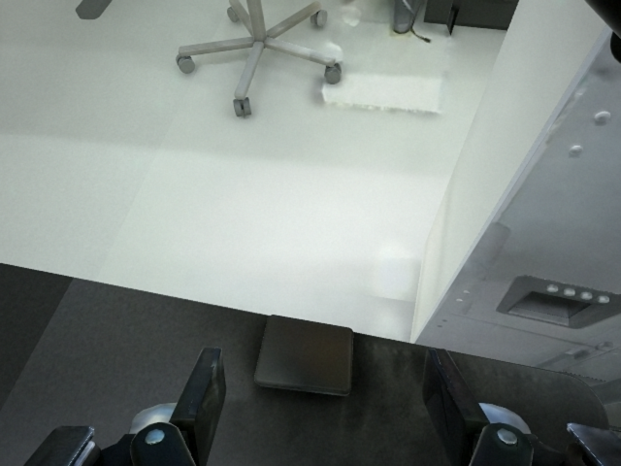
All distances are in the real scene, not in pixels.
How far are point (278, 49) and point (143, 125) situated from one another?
56.1 cm

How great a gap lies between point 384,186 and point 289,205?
295 millimetres

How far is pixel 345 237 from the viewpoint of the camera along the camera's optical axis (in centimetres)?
111.4

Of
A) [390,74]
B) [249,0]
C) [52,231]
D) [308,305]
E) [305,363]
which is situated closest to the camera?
[305,363]

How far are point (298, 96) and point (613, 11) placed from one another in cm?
139.8

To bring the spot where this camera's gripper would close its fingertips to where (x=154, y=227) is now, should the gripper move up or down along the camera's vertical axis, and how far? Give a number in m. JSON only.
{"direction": "up", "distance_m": 0.064}

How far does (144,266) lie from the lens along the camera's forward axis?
110.5 centimetres

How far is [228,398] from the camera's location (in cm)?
20.2

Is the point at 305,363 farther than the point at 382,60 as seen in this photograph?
No

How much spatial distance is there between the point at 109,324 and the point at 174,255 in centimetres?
93.2

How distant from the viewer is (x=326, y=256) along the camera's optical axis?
3.566 ft

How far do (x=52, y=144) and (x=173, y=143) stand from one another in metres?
0.433

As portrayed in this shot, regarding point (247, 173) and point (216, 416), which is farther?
point (247, 173)

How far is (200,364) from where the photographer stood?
0.429 feet

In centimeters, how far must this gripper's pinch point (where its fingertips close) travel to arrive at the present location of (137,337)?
12.4

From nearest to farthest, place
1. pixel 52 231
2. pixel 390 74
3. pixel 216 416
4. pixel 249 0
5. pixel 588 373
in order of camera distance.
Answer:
pixel 216 416, pixel 588 373, pixel 52 231, pixel 249 0, pixel 390 74

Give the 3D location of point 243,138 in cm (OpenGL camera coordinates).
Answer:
(-22.9, 32.1, -132.8)

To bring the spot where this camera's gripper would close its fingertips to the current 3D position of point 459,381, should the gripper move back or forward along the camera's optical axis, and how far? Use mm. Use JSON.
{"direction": "back", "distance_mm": 30}

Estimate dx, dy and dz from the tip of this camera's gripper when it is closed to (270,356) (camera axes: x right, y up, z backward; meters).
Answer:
(-0.025, -0.014, -0.044)

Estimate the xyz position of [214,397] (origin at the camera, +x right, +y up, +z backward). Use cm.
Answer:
(-3.2, -5.5, -13.0)

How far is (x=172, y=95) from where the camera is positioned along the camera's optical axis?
145.7 cm

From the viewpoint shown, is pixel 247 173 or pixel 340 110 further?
pixel 340 110

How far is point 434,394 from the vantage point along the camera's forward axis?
13.3 cm

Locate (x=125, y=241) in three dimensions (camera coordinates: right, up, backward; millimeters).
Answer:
(-543, -24, -1151)

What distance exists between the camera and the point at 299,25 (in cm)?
162.6

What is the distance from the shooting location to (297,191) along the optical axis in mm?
1204

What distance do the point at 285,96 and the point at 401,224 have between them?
2.152 ft
